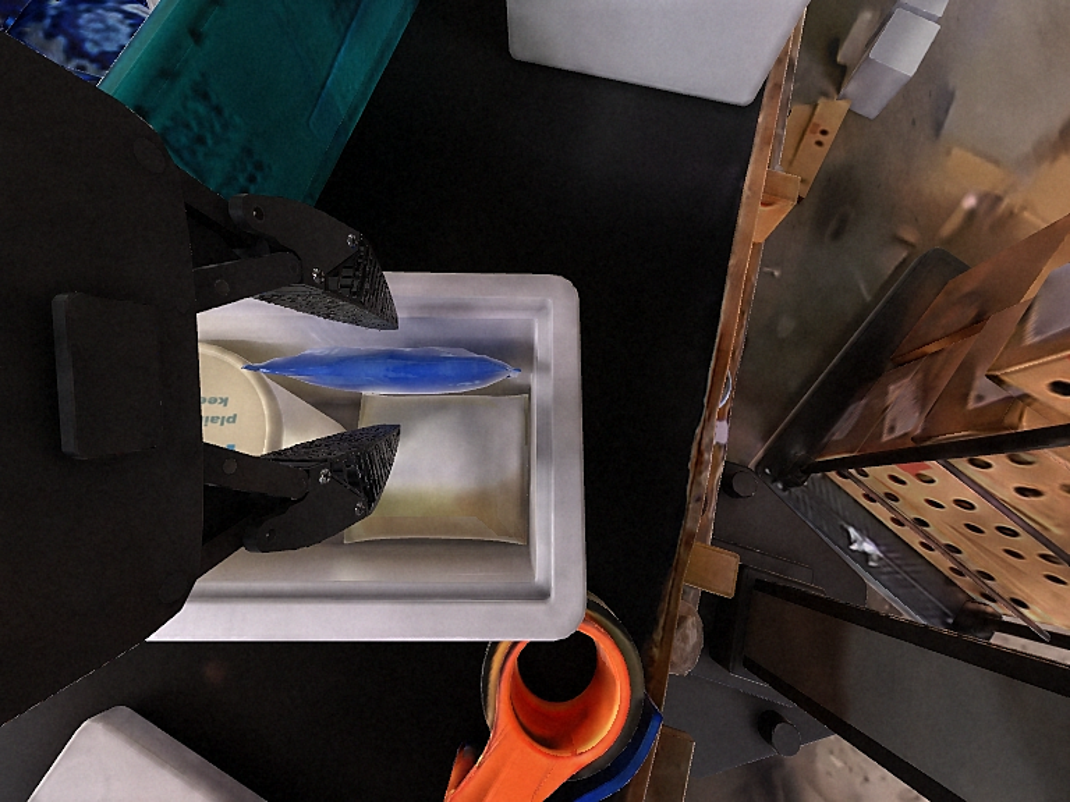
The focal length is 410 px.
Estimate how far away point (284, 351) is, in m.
0.243
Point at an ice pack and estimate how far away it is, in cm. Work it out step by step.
Position in the image: (407, 379)
Opposite edges: (246, 369), (521, 369)
Apparent size = 521 − 246 = 275 px
True size ≈ 11.5 cm
Depth = focal length × true size ÷ apparent size = 410 × 11.5 ÷ 275 = 17.1 cm
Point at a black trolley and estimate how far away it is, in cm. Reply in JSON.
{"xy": [909, 302], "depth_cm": 112.9}
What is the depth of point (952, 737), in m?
0.360
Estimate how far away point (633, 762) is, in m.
0.248
